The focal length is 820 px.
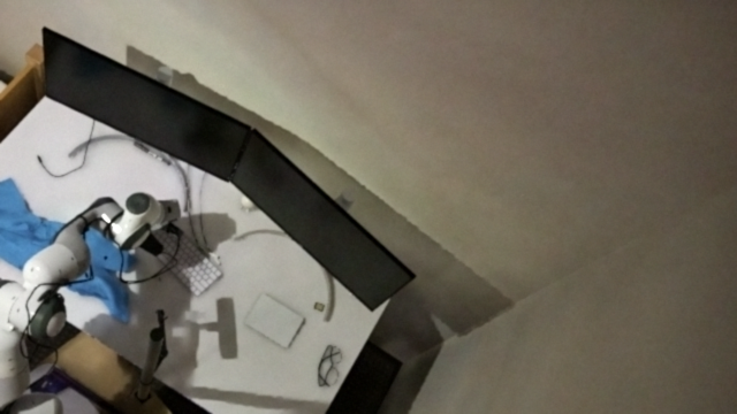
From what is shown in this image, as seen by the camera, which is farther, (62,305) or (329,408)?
(329,408)

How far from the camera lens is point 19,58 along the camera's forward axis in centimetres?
305.9

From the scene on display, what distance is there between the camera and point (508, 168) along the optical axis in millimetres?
2083

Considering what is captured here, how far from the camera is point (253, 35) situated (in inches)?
85.51

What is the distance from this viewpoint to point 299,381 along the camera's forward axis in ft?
8.637

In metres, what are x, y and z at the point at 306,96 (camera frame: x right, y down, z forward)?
(-0.172, -0.311, 2.282)

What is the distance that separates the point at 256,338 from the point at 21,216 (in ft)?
2.692

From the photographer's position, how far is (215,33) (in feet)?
7.412

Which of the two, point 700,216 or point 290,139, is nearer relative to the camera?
point 700,216

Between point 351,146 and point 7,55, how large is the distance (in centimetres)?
155.4

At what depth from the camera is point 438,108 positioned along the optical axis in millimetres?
2029

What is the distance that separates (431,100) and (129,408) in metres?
1.440

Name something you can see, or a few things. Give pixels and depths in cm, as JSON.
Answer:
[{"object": "flat trackpad", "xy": [275, 315], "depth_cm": 267.4}, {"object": "desk monitor", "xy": [154, 100], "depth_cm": 231.5}, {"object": "spectacles", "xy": [331, 378], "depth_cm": 265.5}]

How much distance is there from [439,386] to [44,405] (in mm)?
1317

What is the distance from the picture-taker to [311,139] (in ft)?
8.080

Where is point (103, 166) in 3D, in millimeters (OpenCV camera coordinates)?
(-875, -135, 2690)

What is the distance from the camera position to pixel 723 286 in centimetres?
152.4

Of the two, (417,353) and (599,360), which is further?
(417,353)
